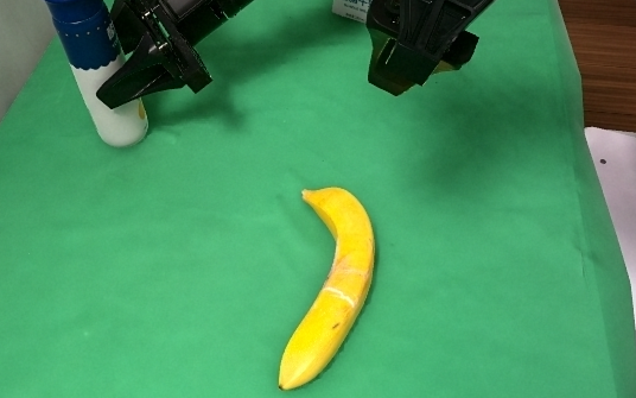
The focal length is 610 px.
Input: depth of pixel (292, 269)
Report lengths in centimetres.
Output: 50.6
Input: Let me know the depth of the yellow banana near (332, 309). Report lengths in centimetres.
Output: 45.1
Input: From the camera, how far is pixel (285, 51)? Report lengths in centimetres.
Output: 68.2
